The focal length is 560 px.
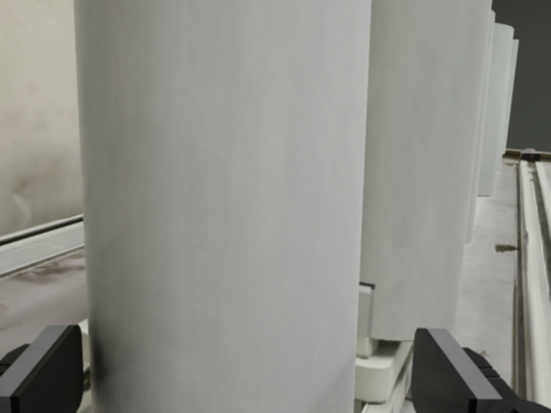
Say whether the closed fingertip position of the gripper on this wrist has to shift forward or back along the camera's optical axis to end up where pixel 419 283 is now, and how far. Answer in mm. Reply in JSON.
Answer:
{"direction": "forward", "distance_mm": 103}

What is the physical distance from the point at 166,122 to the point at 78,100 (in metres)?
0.033

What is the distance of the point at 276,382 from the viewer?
0.128 metres

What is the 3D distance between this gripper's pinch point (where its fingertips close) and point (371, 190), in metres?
0.120

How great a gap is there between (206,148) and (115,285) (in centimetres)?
4.0

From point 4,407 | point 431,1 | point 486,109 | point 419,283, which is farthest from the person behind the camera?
point 486,109

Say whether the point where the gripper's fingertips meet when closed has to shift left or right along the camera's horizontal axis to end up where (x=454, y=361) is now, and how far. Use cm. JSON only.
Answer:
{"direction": "right", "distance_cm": 4.6}

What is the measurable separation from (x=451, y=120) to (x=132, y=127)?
16.6 cm

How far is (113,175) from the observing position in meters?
0.124

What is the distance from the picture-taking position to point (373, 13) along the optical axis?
0.786 feet

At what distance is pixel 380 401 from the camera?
0.853 feet

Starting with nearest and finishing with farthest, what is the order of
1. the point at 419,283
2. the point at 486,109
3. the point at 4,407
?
the point at 4,407
the point at 419,283
the point at 486,109

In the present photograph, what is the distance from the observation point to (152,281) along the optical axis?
123 mm

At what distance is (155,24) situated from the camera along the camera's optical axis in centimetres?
11.3

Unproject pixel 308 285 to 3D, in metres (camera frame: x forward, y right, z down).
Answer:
(0.128, 0.007, 0.018)

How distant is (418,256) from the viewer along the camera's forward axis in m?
0.251

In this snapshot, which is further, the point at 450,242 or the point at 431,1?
the point at 450,242

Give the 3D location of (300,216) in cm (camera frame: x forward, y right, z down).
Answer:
(12.4, 0.6, 0.2)

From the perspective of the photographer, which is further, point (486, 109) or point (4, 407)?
point (486, 109)

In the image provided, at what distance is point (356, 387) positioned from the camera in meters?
0.260

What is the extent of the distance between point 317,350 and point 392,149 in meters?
0.132

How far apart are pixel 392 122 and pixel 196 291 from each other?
14.9 centimetres

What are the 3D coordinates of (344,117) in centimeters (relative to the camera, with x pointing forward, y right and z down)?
(12.8, 1.6, -2.0)

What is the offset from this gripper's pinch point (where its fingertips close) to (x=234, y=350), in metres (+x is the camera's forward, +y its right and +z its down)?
(-0.027, -0.002, -0.007)

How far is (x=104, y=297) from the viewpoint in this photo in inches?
5.22

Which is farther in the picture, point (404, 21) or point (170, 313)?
point (404, 21)

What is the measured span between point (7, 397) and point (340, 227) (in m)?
0.078
